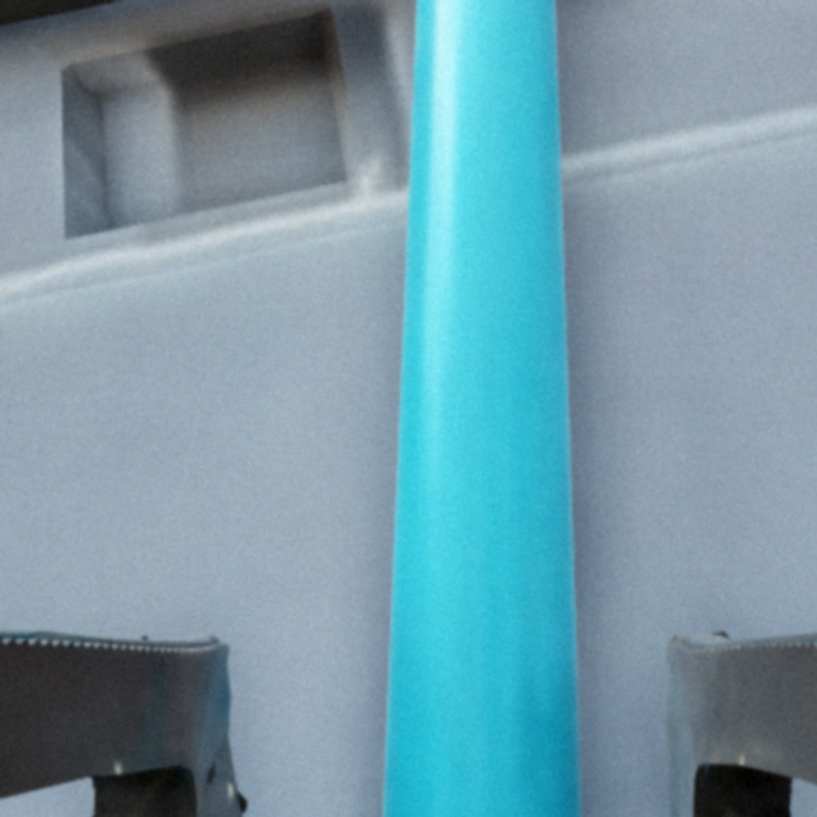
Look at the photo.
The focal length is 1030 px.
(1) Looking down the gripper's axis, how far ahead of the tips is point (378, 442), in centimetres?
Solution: About 4.3 cm along the axis.
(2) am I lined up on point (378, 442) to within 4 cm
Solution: yes
